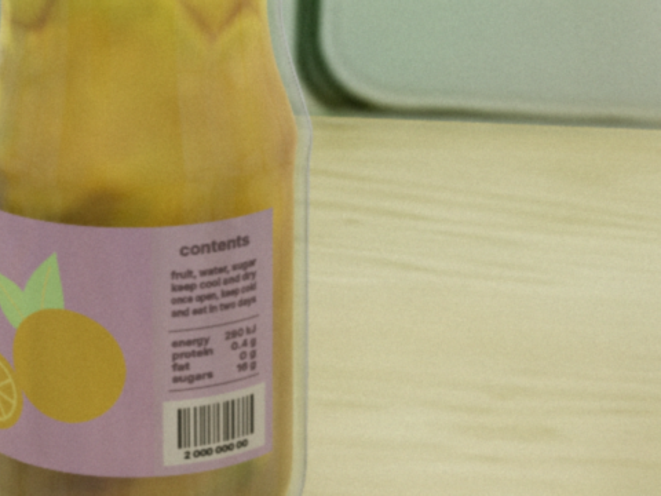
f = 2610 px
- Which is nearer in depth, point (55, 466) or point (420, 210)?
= point (55, 466)
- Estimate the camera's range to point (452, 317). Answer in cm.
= 58.9
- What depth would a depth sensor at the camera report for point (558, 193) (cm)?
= 67.9
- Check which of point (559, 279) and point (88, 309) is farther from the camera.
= point (559, 279)
